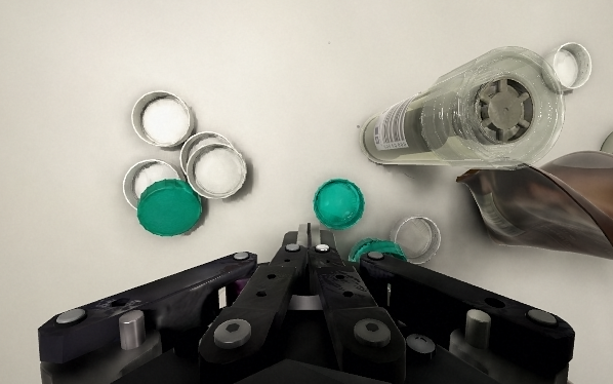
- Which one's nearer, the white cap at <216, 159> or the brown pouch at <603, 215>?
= brown pouch
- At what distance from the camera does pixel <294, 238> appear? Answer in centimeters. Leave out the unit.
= 14
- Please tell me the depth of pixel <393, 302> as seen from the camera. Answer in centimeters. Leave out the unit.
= 11
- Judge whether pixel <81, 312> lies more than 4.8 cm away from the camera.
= Yes
